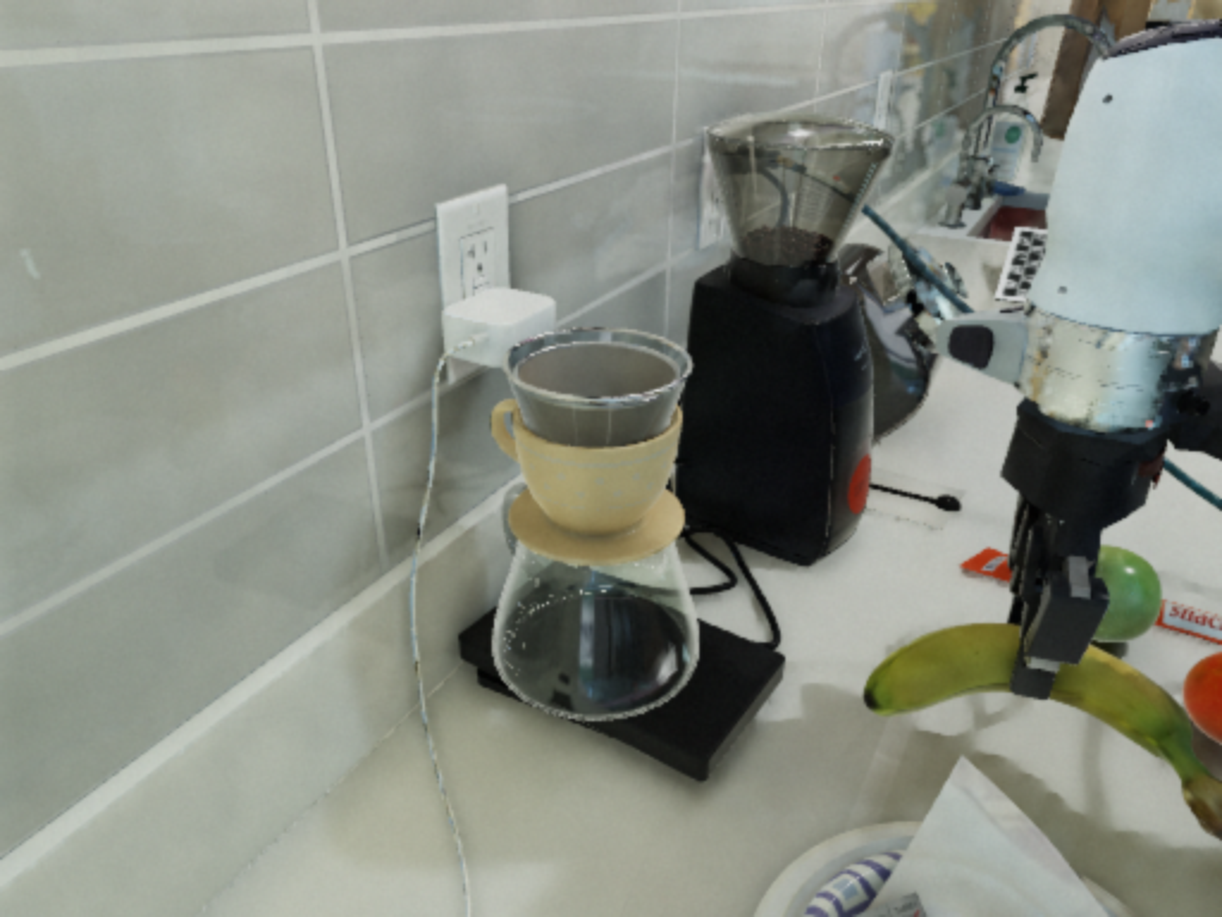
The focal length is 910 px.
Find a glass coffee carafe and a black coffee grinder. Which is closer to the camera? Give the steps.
Glass coffee carafe: pixel (607, 631), depth ≈ 54.6 cm
Black coffee grinder: pixel (788, 395), depth ≈ 71.7 cm
Comparison: 54.6 < 71.7
Closer: glass coffee carafe
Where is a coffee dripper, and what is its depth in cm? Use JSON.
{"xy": [593, 517], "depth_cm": 52.5}
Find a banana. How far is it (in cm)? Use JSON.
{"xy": [1163, 722], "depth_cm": 49.9}
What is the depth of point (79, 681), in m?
0.401
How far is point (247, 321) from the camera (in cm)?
43.5
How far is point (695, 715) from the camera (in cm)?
57.4
